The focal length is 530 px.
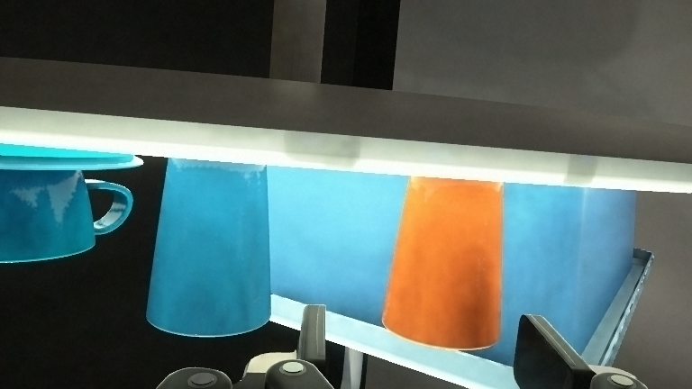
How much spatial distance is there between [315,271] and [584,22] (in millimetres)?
1028

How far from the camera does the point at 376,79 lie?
1.600 metres

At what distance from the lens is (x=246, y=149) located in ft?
0.434

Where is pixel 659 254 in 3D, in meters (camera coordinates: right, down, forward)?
(0.583, 0.112, 0.992)

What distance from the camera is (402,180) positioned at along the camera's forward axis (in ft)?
0.897

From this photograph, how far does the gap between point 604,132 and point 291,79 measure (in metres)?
0.410

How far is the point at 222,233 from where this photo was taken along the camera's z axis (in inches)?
6.23

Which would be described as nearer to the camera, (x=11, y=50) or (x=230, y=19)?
(x=11, y=50)

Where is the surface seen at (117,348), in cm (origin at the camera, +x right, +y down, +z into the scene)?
(-54.1, 36.4, 126.1)

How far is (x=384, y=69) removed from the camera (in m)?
1.565

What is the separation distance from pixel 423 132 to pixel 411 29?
4.620 feet

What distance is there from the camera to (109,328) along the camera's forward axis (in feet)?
4.072

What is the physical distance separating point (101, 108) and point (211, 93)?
3.3 centimetres

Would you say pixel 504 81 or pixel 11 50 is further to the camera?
pixel 504 81

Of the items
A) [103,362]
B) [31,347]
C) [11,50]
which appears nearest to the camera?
[11,50]

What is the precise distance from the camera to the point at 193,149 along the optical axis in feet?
0.433

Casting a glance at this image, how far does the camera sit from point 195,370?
112 millimetres

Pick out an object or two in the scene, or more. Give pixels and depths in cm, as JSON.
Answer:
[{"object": "orange cup", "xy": [443, 240], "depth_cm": 16.4}, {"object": "blue cup", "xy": [195, 241], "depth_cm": 15.7}]
